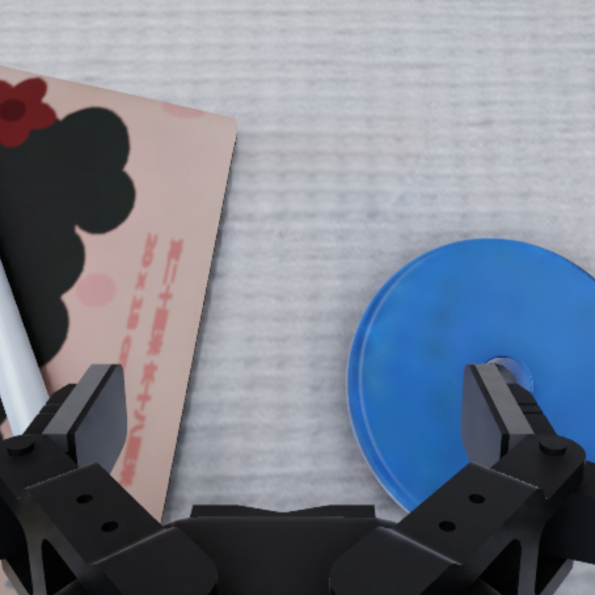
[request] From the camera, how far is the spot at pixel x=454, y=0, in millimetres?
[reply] Around 296 mm.
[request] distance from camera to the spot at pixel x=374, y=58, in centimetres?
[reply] Around 28.9 cm.
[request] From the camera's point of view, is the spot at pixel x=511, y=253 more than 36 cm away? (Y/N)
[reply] N.
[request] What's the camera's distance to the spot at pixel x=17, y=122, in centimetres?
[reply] Around 27.4 cm.
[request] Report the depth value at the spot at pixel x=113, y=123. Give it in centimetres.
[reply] Around 27.5 cm.
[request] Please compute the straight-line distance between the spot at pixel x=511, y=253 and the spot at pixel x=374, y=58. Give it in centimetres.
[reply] Around 9.9 cm.
